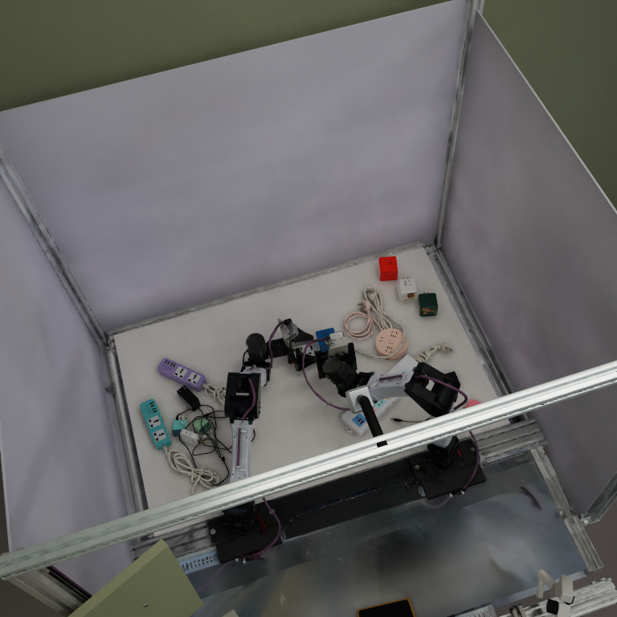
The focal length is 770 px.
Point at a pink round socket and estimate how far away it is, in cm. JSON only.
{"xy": [390, 341], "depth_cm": 247.0}
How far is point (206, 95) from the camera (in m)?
1.954
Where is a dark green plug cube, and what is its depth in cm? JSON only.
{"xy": [430, 301], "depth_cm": 250.9}
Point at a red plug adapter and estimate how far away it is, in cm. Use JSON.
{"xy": [384, 263], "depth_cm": 259.8}
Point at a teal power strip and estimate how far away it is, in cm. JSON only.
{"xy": [161, 443], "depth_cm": 232.3}
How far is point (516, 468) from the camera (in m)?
2.251
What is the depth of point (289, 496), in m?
2.249
